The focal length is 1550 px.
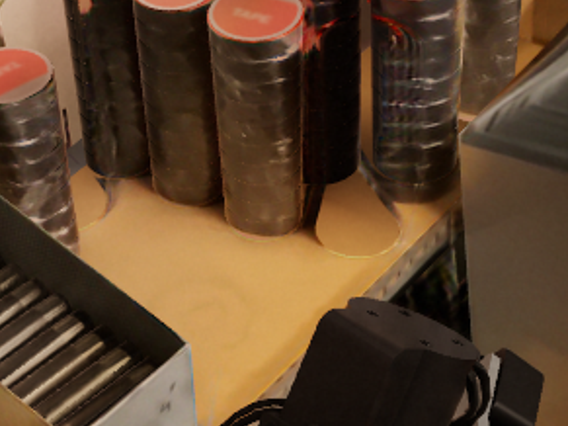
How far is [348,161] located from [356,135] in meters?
0.021

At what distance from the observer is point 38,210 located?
112.5 cm

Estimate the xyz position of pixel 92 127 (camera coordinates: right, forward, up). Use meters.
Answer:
(-0.153, 1.233, 0.068)

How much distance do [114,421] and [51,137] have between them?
239 millimetres

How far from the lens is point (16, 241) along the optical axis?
109.8 centimetres

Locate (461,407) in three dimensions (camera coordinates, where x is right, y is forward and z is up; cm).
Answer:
(8.0, 72.0, -8.9)

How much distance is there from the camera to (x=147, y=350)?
1.035m

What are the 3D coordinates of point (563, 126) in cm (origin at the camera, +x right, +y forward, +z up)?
(20.0, 114.9, 6.3)

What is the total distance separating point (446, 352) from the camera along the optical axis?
0.614 m

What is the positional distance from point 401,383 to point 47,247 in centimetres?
50.9

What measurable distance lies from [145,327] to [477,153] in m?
0.287

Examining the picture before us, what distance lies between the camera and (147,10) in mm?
1118

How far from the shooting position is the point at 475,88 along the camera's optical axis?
4.192 feet

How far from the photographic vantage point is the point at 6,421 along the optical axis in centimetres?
97.7

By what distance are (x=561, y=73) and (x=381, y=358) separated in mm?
650

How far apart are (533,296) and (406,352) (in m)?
0.612

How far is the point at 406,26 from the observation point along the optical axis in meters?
1.147

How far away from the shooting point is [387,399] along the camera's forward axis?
23.66 inches
